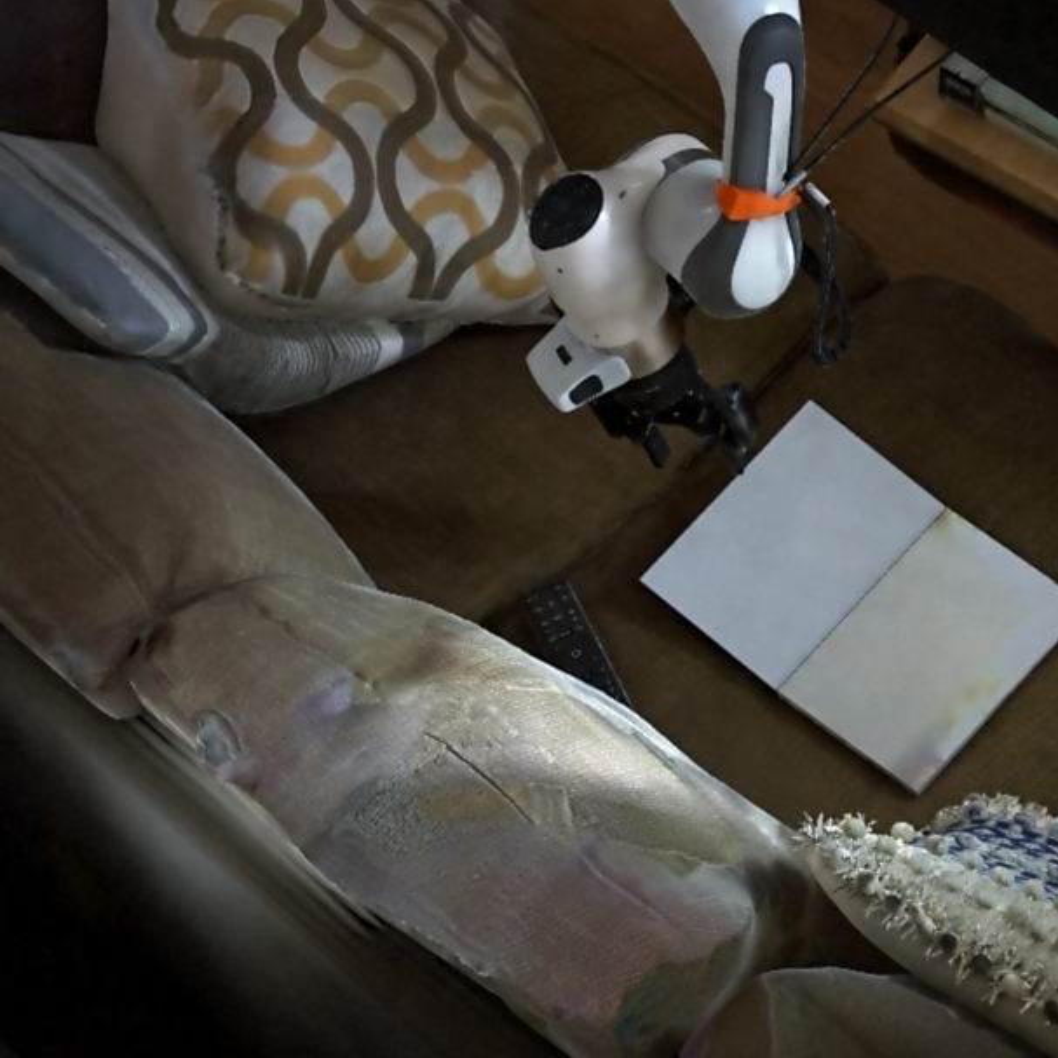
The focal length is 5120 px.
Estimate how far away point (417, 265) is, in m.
4.411
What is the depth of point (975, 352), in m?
4.536
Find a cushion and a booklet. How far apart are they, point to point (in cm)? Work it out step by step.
Cushion: at (297, 682), depth ≈ 391.9 cm
Booklet: at (895, 602), depth ≈ 438.1 cm
Offset across the image ≈ 48.0 cm
Depth offset = 438.1 - 391.9 = 46.2 cm
Distance = √(offset across the image² + depth offset²) = √(48.0² + 46.2²) = 66.6 cm
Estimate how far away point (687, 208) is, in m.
4.099
